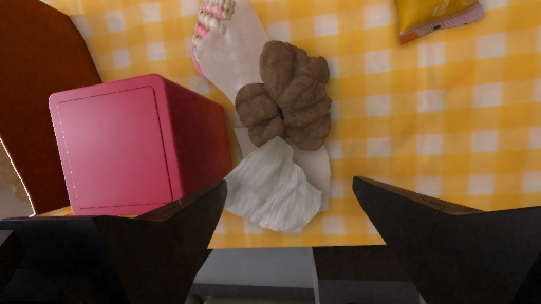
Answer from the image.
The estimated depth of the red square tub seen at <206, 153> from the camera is 17.2 centimeters.
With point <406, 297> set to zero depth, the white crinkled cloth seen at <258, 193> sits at -4.0 centimeters.
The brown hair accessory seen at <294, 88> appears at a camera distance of 16.7 centimeters.
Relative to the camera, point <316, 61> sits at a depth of 18.0 centimeters.
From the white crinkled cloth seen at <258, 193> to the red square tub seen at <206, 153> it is 7.5 centimeters.
